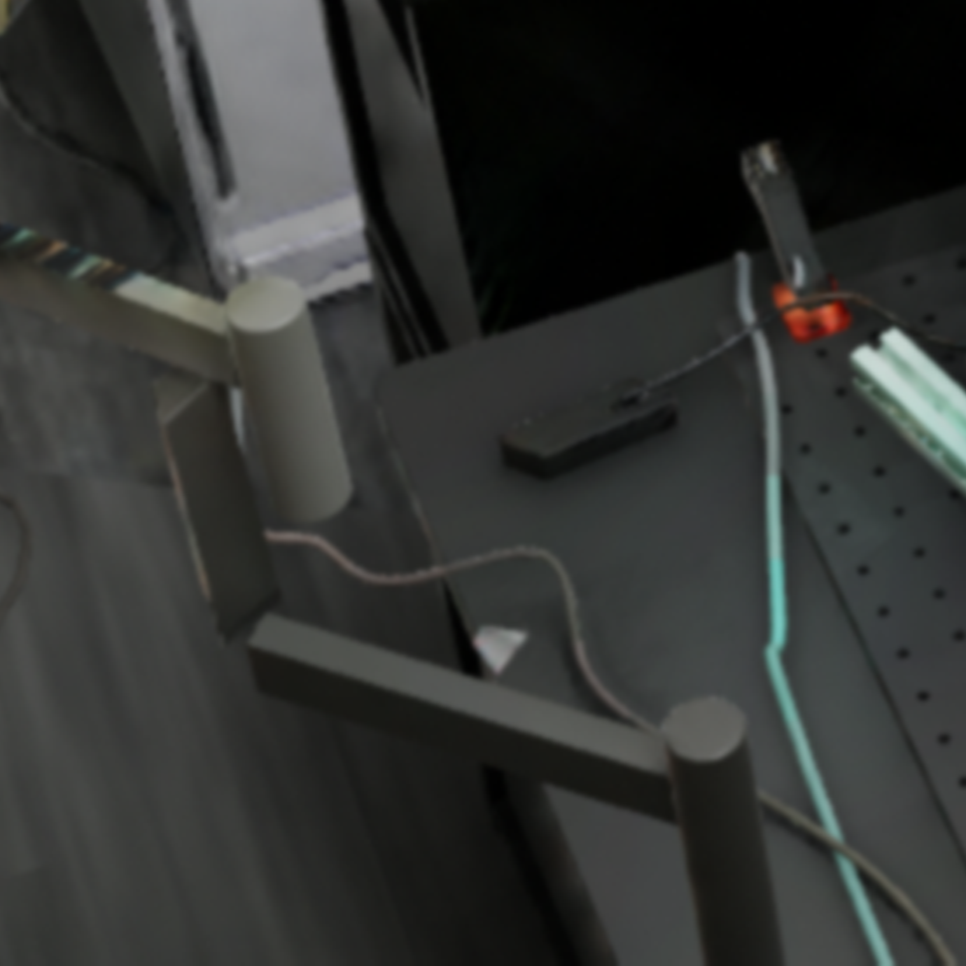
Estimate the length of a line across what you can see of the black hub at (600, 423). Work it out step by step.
Real size ≈ 8.2 cm
Edges: (504, 465), (675, 392)
Apparent size = √((675 − 504)² + (465 − 392)²) = 186 px
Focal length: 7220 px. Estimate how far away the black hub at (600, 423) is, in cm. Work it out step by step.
Distance = focal length × real size / apparent size = 7220 × 8.2 / 186 = 318.3 cm
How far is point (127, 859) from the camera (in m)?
4.210
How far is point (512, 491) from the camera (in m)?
3.178
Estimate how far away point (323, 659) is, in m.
2.772
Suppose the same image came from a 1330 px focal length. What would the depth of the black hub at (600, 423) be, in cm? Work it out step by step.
Distance = focal length × real size / apparent size = 1330 × 8.2 / 186 = 58.6 cm
